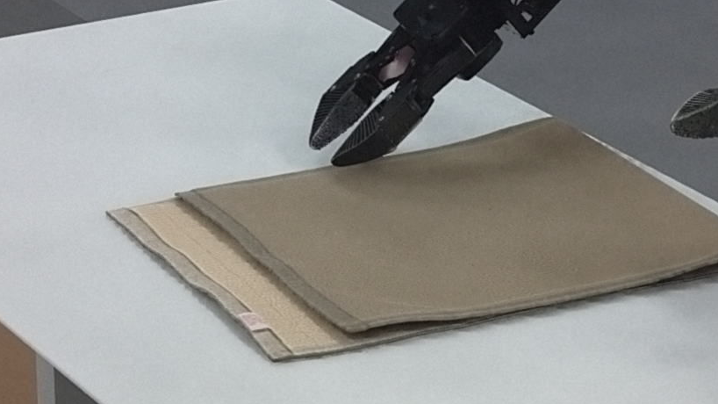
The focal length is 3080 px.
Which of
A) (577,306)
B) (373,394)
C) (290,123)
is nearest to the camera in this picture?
(373,394)

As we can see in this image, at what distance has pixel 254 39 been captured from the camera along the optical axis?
288.4 cm

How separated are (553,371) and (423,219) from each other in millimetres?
286

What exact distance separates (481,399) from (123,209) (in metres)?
0.44

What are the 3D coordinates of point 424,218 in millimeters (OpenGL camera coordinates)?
(52, -13, -2440)

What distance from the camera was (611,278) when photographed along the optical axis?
2.33m

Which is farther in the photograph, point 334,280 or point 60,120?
point 60,120

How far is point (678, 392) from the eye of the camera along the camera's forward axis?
215.6cm

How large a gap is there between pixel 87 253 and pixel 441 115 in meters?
0.42

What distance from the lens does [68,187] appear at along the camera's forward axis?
8.290 feet

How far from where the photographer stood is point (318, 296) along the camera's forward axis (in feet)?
7.51

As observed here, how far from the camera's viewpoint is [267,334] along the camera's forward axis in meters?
2.23

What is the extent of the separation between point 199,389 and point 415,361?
15.9 centimetres

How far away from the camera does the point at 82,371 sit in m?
2.19

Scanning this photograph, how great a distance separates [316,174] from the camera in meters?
2.53

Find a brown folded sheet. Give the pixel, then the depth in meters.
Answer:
(441, 213), 2.449 meters

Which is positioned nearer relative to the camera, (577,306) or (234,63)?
(577,306)

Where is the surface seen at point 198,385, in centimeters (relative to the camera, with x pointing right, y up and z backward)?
(-11.3, -12.9, -216.8)
